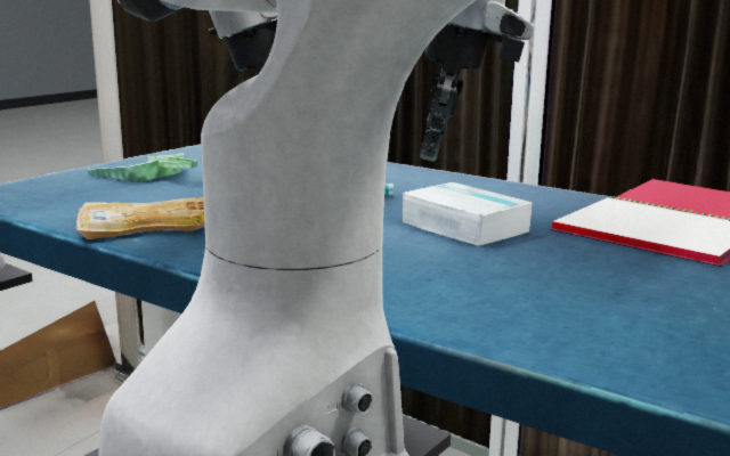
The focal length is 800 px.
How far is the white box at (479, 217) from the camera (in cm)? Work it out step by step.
Physical size ~ 16.4 cm
Edge pixels: (402, 198), (529, 229)
Apparent size = sqrt((529 - 402)**2 + (229 - 198)**2) = 131 px
Depth = focal length * physical size / apparent size = 800 * 16.4 / 131 = 100.2 cm
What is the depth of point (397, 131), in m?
1.640
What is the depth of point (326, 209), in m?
0.444
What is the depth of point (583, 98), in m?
1.436
